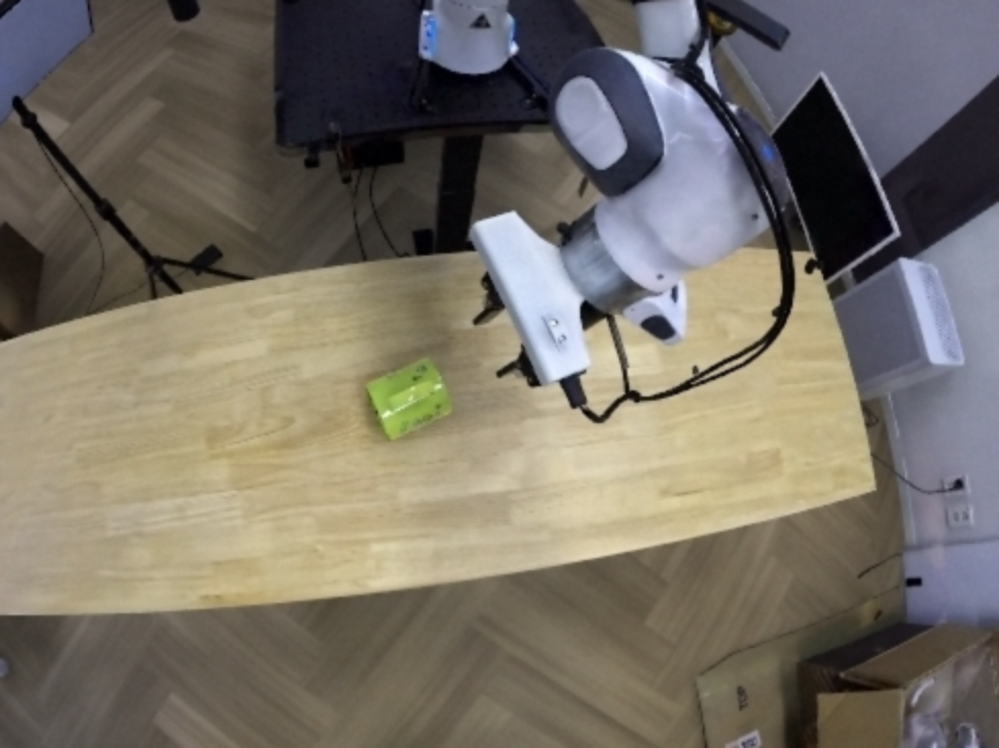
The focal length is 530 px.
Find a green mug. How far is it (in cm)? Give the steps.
Pixel: (395, 399)
Edge pixels: (376, 413), (442, 382)
Span in the image = sqrt((442 - 376)^2 + (413 - 382)^2) = 73 px
Actual span ≈ 9.7 cm
Distance = focal length * actual span / span in the image = 530 * 9.7 / 73 = 70.4 cm
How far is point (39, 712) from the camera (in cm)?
127.5
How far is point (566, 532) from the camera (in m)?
0.756
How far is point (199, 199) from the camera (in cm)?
158.9
